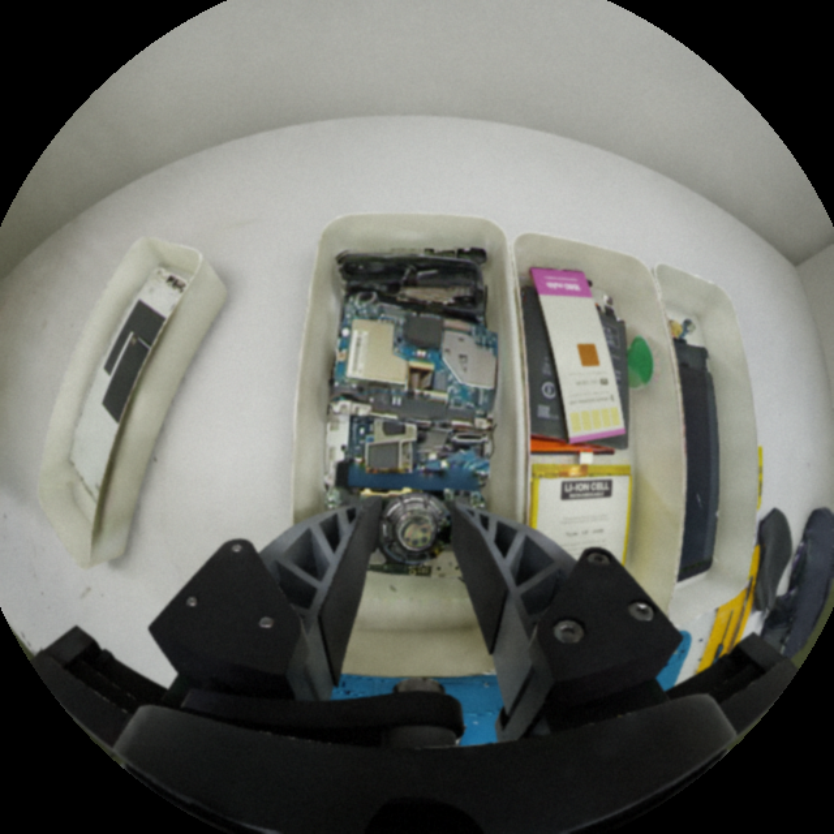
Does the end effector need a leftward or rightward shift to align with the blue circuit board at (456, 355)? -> Right.
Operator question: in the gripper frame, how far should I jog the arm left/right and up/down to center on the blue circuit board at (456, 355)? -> 0.7 inches to the right and 2.5 inches up.
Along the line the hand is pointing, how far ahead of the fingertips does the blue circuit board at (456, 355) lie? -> 1.2 inches.
